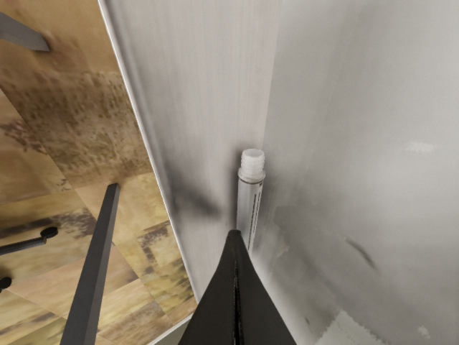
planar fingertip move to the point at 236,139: right: 0 mm, then up: 65 mm
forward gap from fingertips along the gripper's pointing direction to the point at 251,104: 14 mm
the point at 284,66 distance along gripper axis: 5 mm
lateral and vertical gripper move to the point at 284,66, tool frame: right: 18 mm, then up: 96 mm
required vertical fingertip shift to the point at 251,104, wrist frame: up: 82 mm
